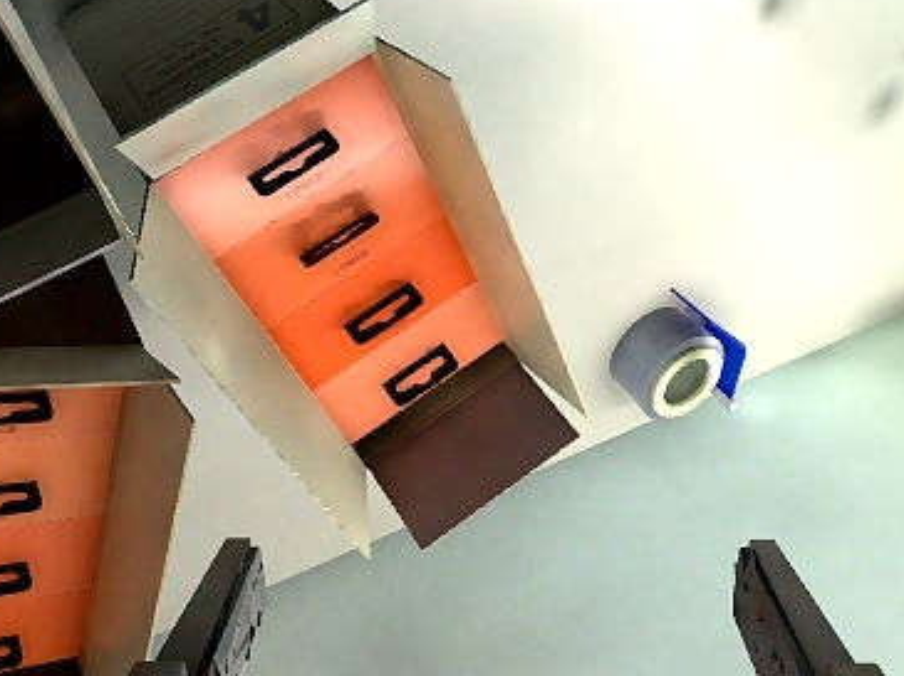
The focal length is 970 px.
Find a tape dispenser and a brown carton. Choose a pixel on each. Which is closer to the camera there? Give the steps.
Tape dispenser: at (667, 342), depth ≈ 90.0 cm
Brown carton: at (481, 437), depth ≈ 55.1 cm
Compare the depths: 55.1 < 90.0
Answer: brown carton
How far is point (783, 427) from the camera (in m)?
1.036
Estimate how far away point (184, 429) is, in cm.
40.9
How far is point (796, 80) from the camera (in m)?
0.854
